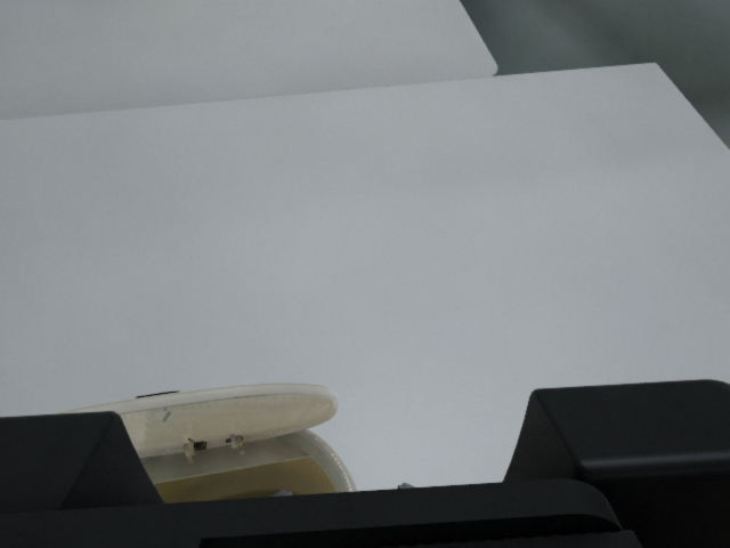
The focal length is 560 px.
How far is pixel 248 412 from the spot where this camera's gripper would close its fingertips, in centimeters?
8.0

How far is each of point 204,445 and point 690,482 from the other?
0.849 feet

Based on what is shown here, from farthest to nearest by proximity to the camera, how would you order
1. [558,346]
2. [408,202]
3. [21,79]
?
1. [21,79]
2. [408,202]
3. [558,346]

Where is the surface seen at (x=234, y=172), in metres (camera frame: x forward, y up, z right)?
(0.565, 0.101, -0.131)

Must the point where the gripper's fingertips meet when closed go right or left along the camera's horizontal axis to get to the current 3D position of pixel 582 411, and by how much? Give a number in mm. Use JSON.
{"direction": "right", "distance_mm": 24}

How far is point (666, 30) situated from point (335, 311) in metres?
0.943

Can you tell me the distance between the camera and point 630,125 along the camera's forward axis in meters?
0.644

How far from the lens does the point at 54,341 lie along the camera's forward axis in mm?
446

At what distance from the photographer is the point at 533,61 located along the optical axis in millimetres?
1266

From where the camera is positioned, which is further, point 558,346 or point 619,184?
point 619,184

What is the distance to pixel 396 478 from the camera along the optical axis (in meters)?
0.398

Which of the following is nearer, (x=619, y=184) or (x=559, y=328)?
(x=559, y=328)

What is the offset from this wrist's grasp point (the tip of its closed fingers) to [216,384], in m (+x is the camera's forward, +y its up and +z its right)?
(0.278, -0.023, -0.109)

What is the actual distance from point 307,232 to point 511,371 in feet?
0.722

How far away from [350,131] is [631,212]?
30.0cm

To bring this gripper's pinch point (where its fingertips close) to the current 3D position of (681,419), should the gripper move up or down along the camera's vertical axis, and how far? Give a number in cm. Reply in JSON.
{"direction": "up", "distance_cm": 5.0}

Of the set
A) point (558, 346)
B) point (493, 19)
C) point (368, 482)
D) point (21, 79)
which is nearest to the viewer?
point (368, 482)

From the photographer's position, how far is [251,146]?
23.17 inches

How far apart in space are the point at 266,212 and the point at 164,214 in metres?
0.094

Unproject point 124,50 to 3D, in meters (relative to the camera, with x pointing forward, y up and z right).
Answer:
(0.677, 0.268, -0.289)

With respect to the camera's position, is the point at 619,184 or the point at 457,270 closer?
the point at 457,270

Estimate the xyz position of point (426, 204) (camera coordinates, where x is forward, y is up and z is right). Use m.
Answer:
(0.554, 0.068, 0.060)

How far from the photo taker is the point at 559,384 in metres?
0.448

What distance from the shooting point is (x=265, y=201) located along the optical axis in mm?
545

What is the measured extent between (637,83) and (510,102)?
0.171 metres

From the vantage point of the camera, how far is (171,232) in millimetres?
516

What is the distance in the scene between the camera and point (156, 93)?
24.94 inches
